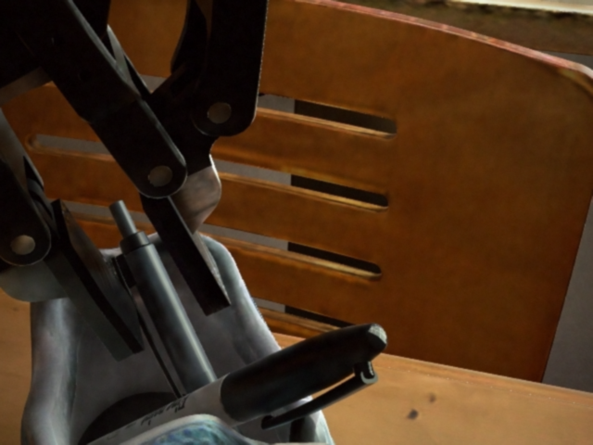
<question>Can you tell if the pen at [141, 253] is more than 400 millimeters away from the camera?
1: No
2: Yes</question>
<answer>1</answer>
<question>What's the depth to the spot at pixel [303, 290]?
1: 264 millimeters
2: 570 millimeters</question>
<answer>2</answer>
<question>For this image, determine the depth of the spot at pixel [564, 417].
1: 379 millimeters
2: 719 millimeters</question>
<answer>1</answer>
